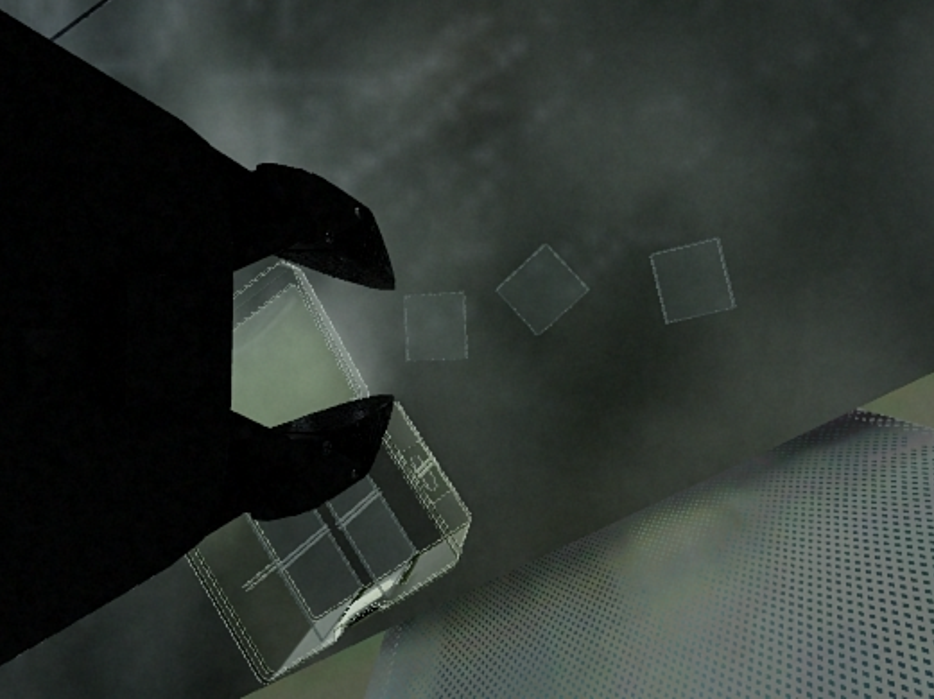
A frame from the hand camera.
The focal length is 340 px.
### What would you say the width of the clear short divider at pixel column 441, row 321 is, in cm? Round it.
5

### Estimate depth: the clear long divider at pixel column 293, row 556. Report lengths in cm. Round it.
23

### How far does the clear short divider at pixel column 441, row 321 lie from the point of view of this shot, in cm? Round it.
26

